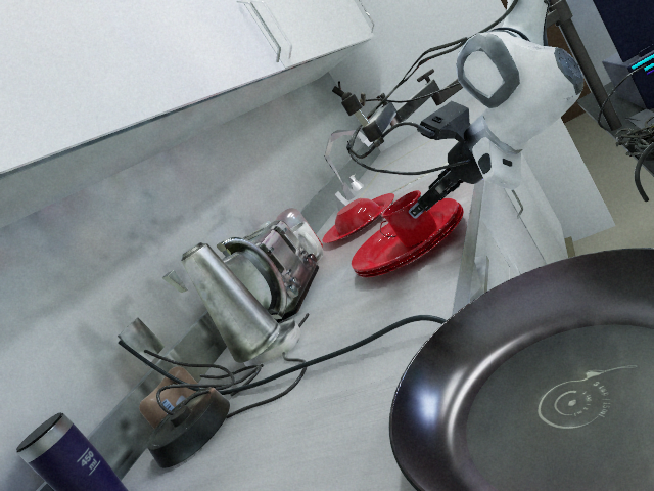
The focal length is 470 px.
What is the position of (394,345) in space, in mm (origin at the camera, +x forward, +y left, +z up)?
(696, -100, -147)

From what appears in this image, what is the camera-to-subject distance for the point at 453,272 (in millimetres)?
788

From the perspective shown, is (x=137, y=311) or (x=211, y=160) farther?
(x=211, y=160)

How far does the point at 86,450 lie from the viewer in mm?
748

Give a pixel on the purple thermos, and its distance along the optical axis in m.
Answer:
[53,453], 0.714 m

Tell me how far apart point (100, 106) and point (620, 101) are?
54.05 inches

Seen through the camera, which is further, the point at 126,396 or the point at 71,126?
the point at 126,396

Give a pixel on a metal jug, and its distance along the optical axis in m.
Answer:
(264,335), 0.939 m

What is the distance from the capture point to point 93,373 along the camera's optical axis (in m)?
0.919

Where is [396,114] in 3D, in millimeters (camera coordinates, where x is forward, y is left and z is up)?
(941, -139, 262)

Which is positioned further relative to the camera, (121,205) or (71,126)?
(121,205)

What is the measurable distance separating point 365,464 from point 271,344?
0.461 metres

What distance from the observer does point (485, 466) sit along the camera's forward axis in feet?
1.345

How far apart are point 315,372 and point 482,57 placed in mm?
548

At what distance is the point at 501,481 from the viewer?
1.276 feet

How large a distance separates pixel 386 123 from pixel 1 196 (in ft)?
1.977

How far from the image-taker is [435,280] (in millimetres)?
801

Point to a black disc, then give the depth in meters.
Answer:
[199, 410], 0.824 meters

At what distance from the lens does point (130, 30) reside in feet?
2.822

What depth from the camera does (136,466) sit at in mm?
874
